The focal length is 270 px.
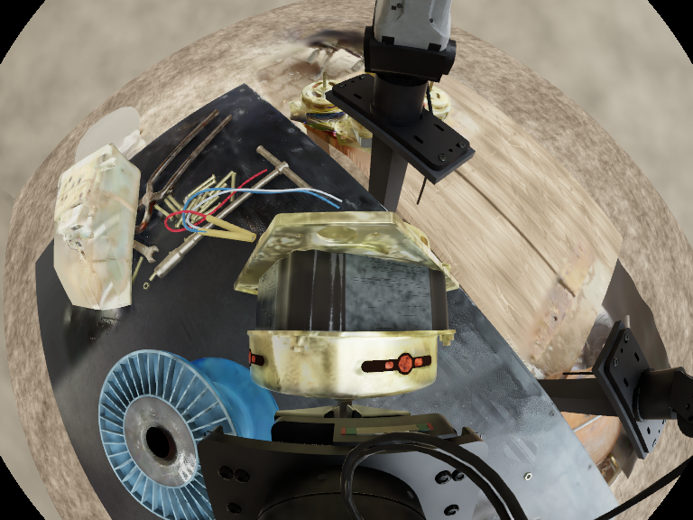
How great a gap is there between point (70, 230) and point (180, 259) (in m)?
0.142

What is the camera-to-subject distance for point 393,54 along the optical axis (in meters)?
0.190

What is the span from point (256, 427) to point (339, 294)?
0.533ft

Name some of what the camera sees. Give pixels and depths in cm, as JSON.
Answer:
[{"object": "cream container", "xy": [101, 256], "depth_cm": 22.1}]

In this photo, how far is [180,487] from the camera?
105 mm

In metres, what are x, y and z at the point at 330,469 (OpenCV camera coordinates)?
(-0.005, 0.065, 0.067)

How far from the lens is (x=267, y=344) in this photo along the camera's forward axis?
12.5 cm

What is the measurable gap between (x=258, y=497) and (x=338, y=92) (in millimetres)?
409

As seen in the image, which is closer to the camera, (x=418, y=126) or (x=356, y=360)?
(x=356, y=360)

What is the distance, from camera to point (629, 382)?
0.174 m

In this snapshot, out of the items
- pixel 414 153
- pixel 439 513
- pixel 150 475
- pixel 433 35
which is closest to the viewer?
pixel 439 513

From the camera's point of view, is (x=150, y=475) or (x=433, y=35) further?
(x=433, y=35)

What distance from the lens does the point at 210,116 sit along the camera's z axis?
0.336 metres

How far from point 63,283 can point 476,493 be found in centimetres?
46.2

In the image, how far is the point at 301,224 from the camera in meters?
0.091

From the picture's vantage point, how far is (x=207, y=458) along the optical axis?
2.74 inches

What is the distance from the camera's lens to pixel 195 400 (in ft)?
0.420

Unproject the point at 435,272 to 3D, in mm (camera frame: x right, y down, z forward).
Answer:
(53, 7, 157)
